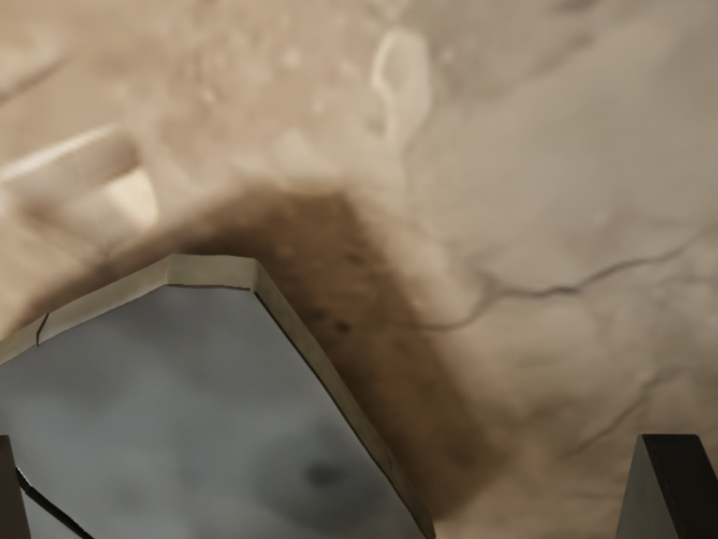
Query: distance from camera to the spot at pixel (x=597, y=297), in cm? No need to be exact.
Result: About 41 cm.
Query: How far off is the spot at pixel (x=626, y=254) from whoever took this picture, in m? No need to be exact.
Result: About 0.40 m.
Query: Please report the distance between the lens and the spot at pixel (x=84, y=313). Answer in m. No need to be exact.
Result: About 0.37 m.
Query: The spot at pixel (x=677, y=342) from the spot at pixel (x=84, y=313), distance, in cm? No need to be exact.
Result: About 24 cm.
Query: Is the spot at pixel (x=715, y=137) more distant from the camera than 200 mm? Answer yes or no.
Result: Yes.
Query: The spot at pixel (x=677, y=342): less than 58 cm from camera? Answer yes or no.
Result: Yes.
